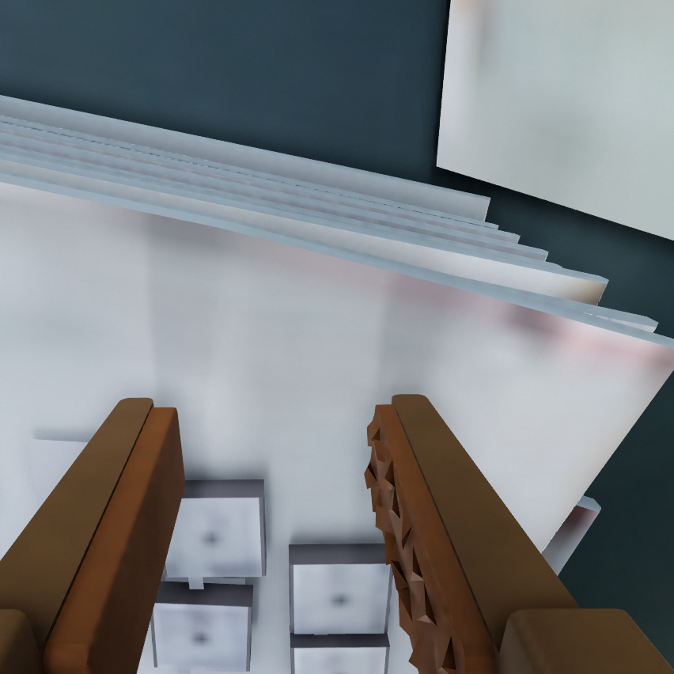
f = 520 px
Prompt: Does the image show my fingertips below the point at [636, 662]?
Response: no

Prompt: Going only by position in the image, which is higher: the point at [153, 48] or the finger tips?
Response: the point at [153, 48]

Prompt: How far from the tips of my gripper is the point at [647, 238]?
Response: 0.114 m

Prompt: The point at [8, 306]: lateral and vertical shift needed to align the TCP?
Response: left: 0.037 m, then up: 0.015 m

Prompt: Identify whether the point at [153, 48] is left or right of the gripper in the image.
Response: left

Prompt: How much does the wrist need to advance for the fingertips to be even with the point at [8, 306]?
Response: 0.012 m

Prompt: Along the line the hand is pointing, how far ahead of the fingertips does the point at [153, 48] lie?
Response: 0.074 m

